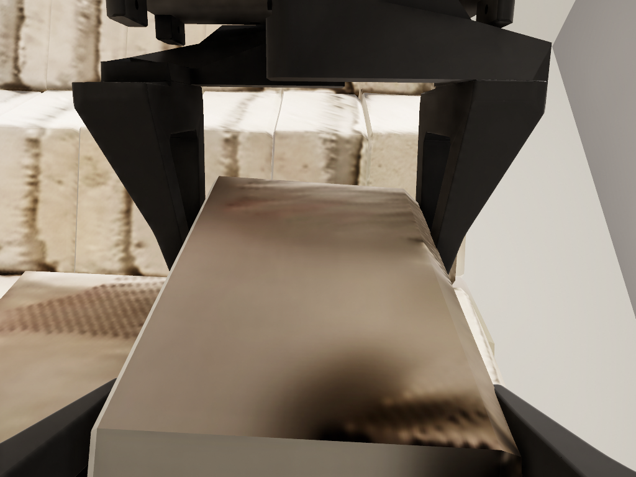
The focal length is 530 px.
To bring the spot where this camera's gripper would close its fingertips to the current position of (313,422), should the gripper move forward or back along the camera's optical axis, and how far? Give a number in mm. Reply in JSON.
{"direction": "back", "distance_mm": 24}

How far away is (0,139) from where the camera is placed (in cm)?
40.2

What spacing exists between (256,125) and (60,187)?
15.6 centimetres

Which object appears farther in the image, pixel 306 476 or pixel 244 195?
pixel 244 195

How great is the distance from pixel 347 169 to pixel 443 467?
31.8 cm

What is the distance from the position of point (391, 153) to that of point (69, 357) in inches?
10.98

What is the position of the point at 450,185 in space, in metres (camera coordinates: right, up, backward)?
(0.037, 0.015, -0.146)

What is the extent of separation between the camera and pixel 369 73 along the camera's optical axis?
0.426 ft

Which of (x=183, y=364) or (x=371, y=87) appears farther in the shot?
(x=371, y=87)

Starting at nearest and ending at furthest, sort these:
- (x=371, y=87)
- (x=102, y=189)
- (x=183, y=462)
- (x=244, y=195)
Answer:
(x=183, y=462) → (x=244, y=195) → (x=102, y=189) → (x=371, y=87)

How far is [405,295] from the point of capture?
0.412ft

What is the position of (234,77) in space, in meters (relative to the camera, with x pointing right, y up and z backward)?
(-0.028, 0.053, -0.176)

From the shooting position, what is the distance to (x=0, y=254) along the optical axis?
40.2cm

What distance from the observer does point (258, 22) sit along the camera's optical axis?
18.3 cm

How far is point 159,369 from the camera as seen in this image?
0.10 m

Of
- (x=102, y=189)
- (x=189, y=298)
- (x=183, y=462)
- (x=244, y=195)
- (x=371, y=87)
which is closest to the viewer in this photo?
(x=183, y=462)

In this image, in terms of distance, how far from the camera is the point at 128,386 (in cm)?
9.3

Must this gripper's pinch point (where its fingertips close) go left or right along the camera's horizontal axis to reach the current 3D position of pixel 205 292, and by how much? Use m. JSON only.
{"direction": "left", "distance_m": 0.023}

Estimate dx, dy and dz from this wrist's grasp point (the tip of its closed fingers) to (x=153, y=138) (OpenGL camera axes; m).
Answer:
(-0.040, 0.061, -0.024)

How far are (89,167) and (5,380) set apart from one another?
0.896 feet

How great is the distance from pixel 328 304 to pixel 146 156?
0.209ft

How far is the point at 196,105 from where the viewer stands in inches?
7.26

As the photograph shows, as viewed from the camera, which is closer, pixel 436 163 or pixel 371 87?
pixel 436 163

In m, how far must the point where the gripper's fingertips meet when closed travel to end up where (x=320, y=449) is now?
0.03

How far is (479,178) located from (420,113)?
0.06 metres

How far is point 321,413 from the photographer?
0.297 ft

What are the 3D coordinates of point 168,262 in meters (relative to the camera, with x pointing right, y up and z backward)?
(-0.046, -0.007, -0.161)
